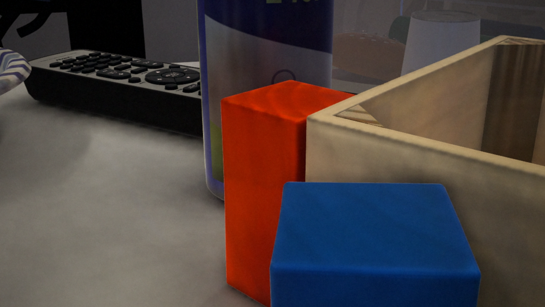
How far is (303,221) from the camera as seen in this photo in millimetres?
98

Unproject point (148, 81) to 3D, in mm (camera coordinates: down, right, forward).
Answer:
(-38, -65, 318)

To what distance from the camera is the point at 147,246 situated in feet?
0.683

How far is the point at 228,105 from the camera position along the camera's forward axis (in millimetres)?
162

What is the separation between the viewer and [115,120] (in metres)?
0.333

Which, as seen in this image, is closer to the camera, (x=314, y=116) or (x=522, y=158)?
(x=314, y=116)

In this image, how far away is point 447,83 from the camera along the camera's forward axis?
0.633 ft

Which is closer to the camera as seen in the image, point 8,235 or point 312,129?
point 312,129

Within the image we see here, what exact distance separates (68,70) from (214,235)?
17.4cm

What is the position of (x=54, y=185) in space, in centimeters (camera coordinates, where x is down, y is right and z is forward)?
(1.3, -9.2, 25.5)

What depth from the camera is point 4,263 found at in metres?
0.198

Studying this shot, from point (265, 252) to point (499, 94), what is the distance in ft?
0.383

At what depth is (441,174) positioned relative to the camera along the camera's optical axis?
0.404 ft

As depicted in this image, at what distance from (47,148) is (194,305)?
5.99 inches

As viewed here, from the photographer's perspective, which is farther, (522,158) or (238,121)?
(522,158)

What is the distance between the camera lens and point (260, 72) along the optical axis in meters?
0.208

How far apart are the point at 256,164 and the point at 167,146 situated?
144mm

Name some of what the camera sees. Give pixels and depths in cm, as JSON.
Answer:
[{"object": "remote", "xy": [148, 91], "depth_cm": 30.5}]
